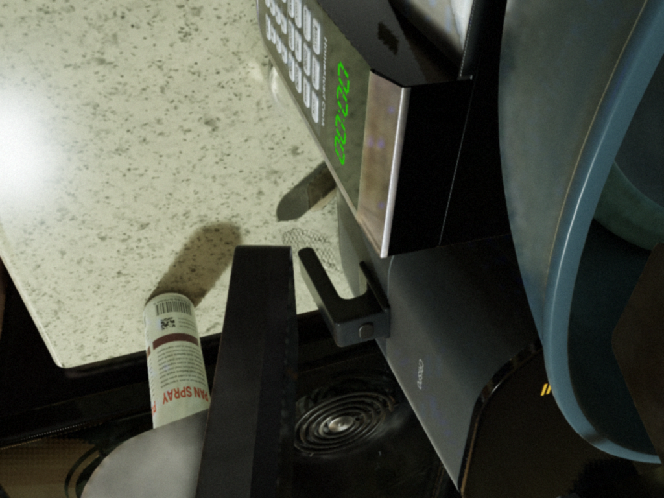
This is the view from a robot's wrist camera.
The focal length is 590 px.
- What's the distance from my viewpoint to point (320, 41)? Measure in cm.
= 28.5
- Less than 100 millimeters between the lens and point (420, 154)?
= No
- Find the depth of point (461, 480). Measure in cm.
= 44.7
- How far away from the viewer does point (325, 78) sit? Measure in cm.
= 28.7
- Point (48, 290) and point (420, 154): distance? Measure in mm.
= 460
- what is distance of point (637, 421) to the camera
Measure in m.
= 0.188
